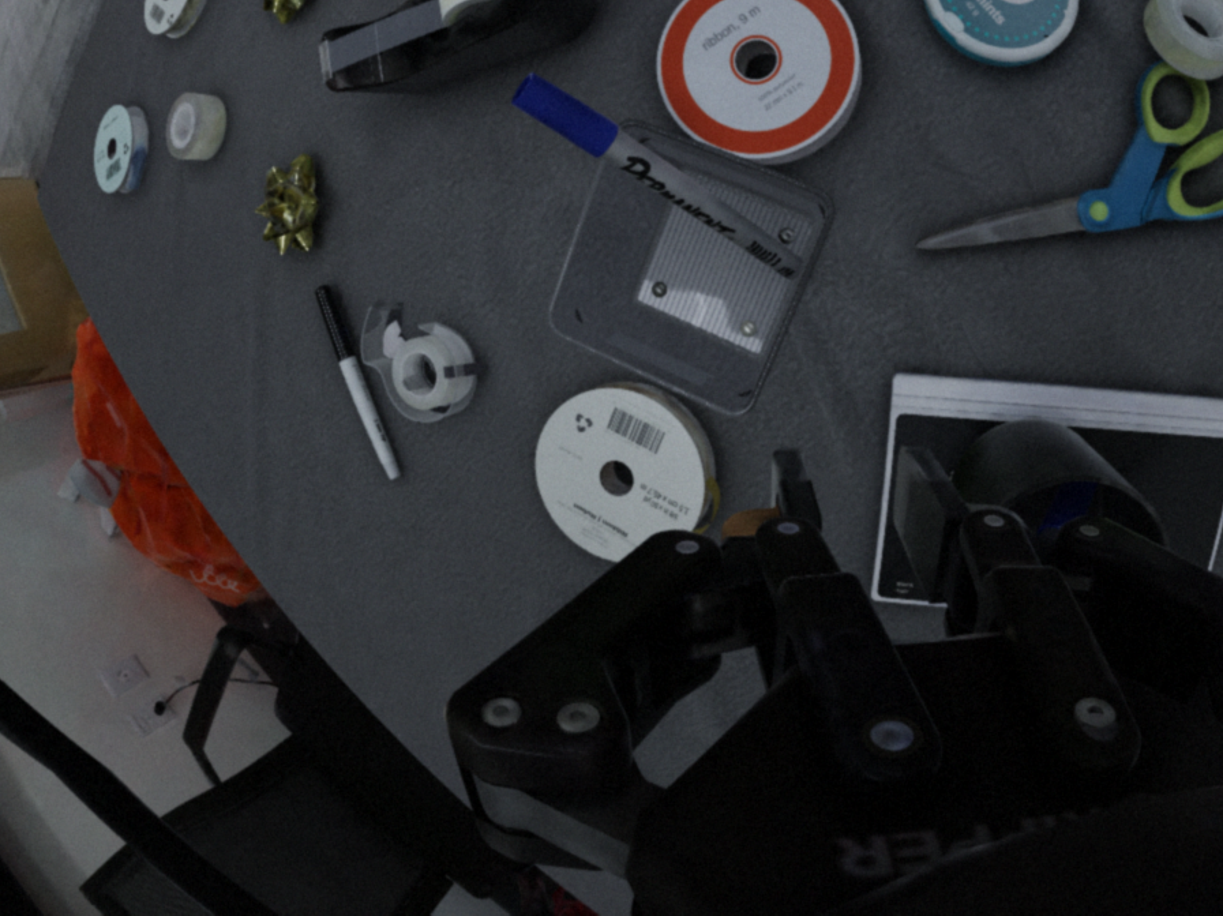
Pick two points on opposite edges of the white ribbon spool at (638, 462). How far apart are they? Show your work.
Real size ≈ 10.2 cm
Opposite edges: (541, 496), (708, 439)
Size in pixels = √((708 - 541)² + (496 - 439)²) = 176 px
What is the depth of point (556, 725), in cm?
7.8
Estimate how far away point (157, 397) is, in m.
0.52
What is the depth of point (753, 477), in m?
0.38
